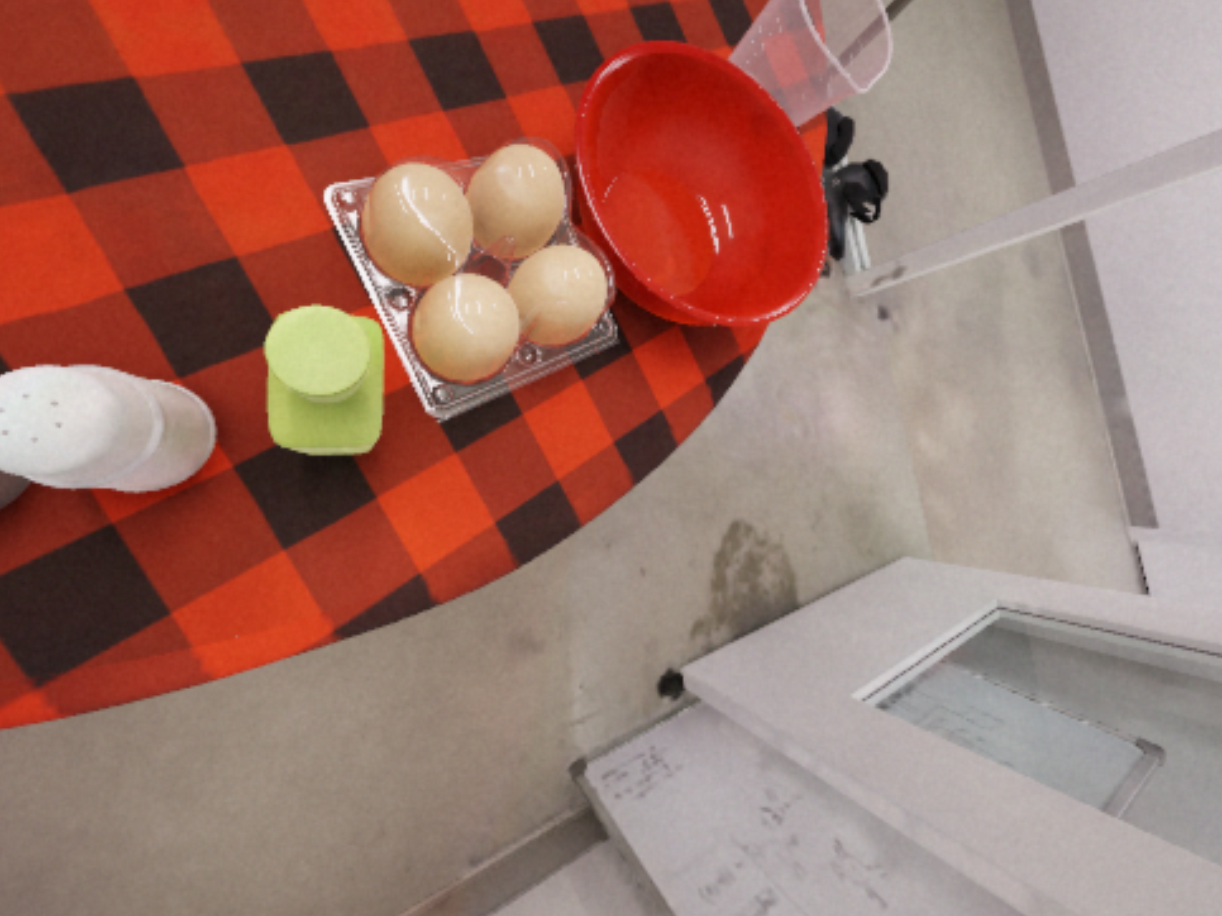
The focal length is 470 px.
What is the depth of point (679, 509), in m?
1.171
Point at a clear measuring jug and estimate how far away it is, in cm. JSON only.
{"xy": [815, 16], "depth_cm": 31.8}
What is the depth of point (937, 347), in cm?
176.6
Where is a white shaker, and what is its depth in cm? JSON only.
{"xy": [79, 406], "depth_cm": 12.2}
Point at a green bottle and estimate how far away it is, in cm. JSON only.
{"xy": [342, 360], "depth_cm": 10.8}
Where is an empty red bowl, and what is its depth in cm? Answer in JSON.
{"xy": [750, 191], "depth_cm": 31.3}
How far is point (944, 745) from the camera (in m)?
0.744
